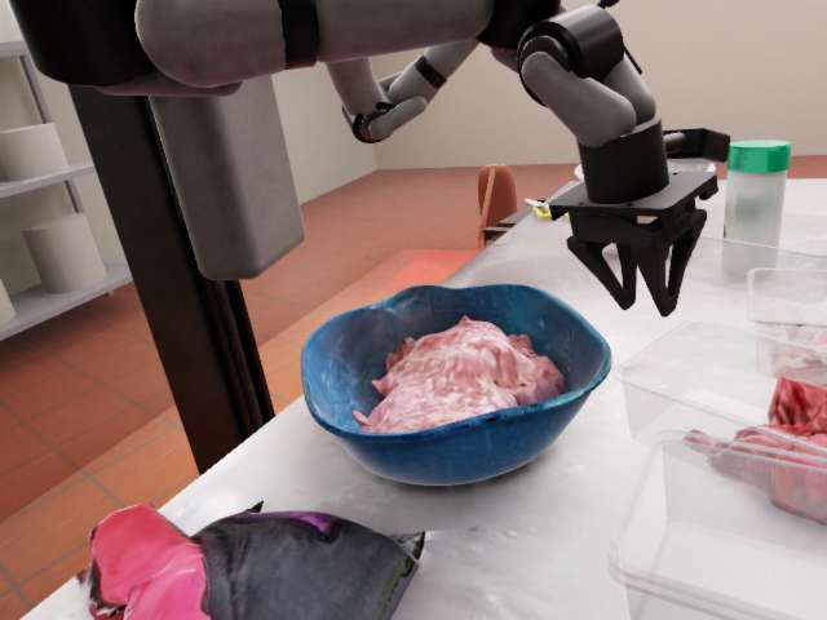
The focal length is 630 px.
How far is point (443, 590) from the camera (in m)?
0.392
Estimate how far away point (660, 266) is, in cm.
43.4
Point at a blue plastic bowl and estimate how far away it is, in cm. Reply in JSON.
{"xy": [474, 454], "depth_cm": 43.8}
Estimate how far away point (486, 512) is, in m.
0.450
